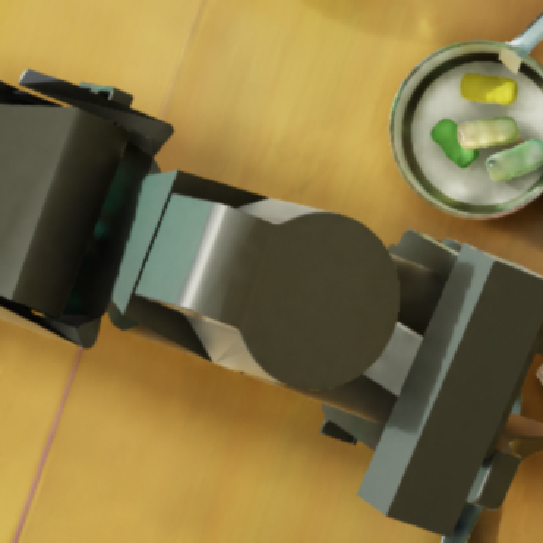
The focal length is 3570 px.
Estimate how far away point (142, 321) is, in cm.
115.2
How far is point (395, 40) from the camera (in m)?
1.39
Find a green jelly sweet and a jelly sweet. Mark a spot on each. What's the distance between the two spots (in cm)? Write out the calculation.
Green jelly sweet: pixel (504, 163), depth ≈ 136.7 cm
Jelly sweet: pixel (477, 129), depth ≈ 136.6 cm
Difference across the image ≈ 1.6 cm
Depth difference = 136.7 − 136.6 = 0.1 cm
Total distance = √(difference across the image² + depth difference²) = √(1.6² + 0.1²) = 1.6 cm
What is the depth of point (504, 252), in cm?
137.6
